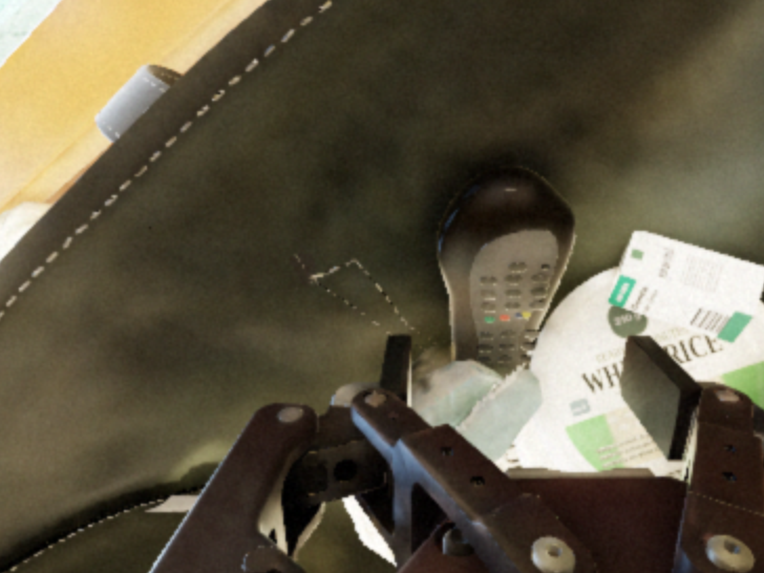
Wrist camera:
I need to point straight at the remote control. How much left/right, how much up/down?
0.3 cm left; 1.6 cm up
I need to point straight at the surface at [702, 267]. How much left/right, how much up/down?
10.9 cm right; 0.4 cm up
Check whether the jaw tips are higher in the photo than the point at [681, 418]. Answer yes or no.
yes
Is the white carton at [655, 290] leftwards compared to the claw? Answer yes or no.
no
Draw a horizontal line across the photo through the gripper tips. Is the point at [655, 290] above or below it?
above
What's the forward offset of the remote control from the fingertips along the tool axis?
approx. 6.5 cm
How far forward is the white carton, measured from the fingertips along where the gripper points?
approx. 8.6 cm
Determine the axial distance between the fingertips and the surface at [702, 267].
approx. 8.5 cm
